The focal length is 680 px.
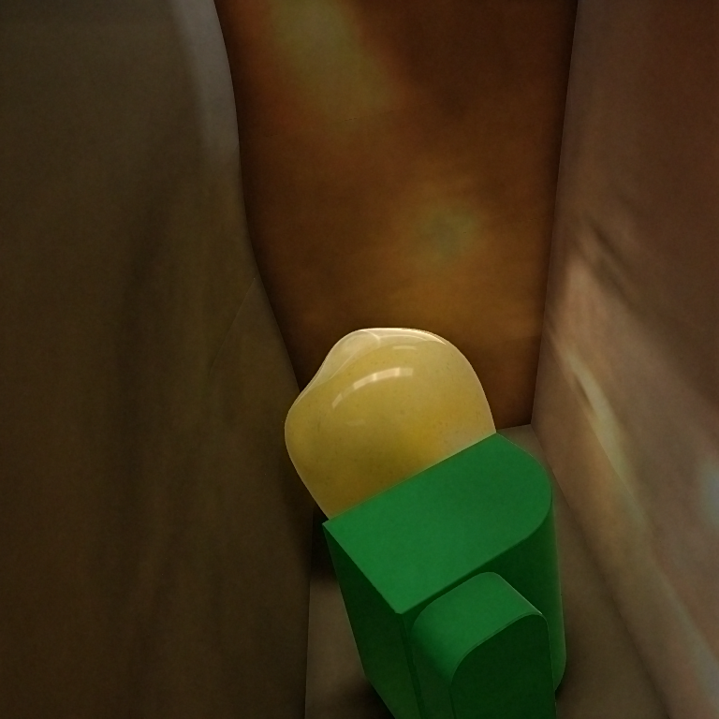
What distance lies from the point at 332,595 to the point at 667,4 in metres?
0.20

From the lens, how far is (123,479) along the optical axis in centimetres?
10.5

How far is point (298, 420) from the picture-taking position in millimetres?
235

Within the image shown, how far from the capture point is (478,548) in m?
0.16

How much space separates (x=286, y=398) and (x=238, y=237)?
0.230 ft

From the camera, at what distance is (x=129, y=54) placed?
12.1 centimetres

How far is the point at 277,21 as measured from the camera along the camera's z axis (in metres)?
0.23

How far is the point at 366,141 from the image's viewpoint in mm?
252

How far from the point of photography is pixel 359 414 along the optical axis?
218 millimetres

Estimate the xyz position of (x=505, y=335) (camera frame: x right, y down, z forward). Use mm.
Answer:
(62, -10, 289)

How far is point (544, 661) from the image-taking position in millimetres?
152

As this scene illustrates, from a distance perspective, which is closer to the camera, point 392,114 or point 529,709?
point 529,709

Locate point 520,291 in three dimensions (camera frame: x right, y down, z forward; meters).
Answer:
(0.066, -0.028, 0.280)

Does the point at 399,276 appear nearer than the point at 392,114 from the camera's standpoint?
No

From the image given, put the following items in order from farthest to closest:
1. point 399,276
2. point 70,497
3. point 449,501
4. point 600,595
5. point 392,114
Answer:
point 399,276 → point 392,114 → point 600,595 → point 449,501 → point 70,497

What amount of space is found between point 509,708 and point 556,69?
20.6cm

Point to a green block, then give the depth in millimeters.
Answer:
(443, 564), 157 millimeters

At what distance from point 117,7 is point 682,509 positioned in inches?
6.32
